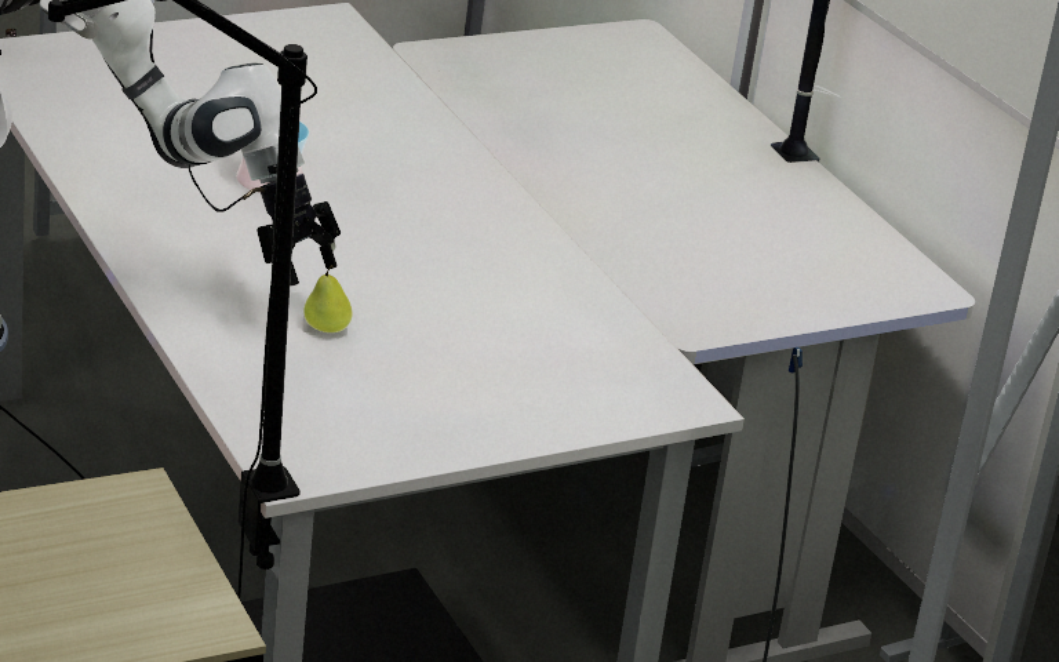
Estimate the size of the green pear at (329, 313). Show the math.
Real size ≈ 8.3 cm
Opposite edges: (315, 285), (338, 332)
Apparent size = √((338 − 315)² + (332 − 285)²) = 52 px
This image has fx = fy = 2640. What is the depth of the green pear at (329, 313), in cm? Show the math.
Distance = focal length × real size / apparent size = 2640 × 8.3 / 52 = 421.4 cm
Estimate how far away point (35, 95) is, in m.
4.824
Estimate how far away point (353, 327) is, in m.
4.241
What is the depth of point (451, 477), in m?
3.921
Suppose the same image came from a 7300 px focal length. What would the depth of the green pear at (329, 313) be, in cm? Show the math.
Distance = focal length × real size / apparent size = 7300 × 8.3 / 52 = 1165.2 cm
